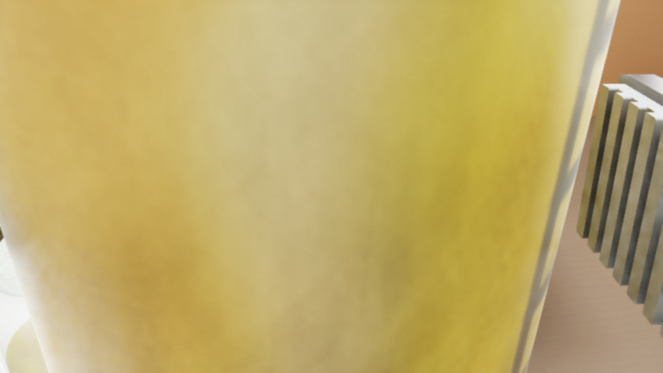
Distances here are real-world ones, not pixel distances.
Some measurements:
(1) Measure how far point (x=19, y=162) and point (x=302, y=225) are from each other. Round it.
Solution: 3 centimeters.
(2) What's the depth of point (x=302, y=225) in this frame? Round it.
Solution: 6 centimeters.
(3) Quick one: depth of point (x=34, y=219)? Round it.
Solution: 7 centimeters.
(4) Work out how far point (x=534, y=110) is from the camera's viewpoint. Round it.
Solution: 6 centimeters.
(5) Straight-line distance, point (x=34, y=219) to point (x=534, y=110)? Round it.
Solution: 5 centimeters.
